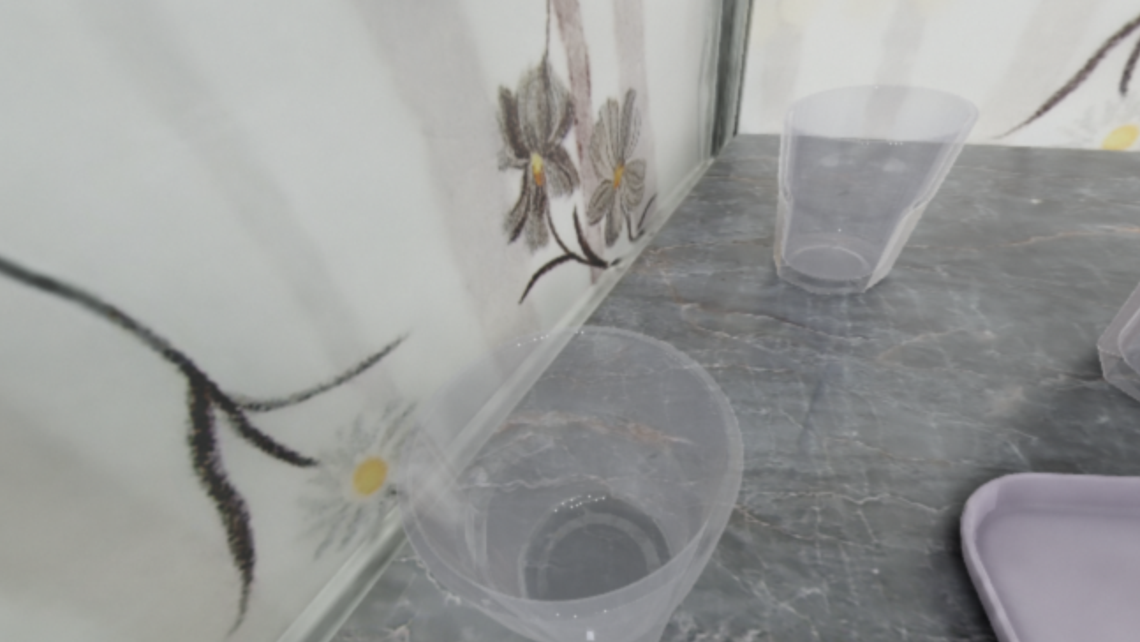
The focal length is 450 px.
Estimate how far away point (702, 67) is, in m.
0.436
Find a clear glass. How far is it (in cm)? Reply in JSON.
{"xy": [888, 143], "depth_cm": 19.9}
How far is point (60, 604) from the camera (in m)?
0.139
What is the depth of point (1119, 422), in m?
0.191
